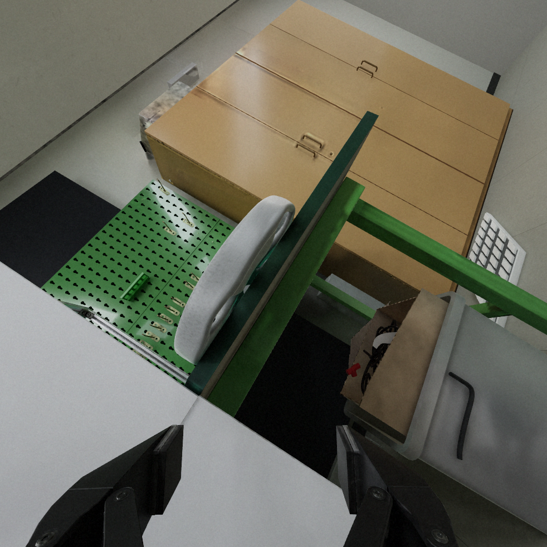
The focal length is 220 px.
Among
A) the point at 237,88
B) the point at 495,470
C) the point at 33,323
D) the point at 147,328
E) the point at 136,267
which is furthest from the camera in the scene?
the point at 237,88

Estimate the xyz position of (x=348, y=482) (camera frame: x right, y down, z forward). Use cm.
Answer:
(3.2, 8.9, 9.2)

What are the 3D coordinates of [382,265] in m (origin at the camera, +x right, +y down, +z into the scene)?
(0.583, -0.041, 1.177)

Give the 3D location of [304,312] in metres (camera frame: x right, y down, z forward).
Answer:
(0.199, 0.250, 1.410)

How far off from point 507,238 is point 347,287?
756 mm

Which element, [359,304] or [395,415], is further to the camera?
[359,304]

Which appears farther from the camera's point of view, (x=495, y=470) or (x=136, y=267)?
(x=136, y=267)

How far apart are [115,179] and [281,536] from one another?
200.2 centimetres

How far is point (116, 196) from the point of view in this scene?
154.4 centimetres

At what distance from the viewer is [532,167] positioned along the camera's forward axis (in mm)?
1191

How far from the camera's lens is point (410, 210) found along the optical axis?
1.312 m

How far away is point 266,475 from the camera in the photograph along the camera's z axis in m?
0.256

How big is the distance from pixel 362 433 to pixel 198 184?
178.2 centimetres

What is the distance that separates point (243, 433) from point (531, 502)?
740mm

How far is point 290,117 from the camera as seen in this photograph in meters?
1.459

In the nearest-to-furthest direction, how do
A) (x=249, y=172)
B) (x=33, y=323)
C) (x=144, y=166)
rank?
(x=33, y=323) → (x=249, y=172) → (x=144, y=166)

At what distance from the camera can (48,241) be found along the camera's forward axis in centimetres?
128.3

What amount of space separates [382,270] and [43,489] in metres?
1.287

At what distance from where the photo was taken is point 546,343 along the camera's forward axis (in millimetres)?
691

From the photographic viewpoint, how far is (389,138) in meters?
1.485

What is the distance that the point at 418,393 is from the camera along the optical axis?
54.5 centimetres

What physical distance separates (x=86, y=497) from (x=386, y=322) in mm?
967
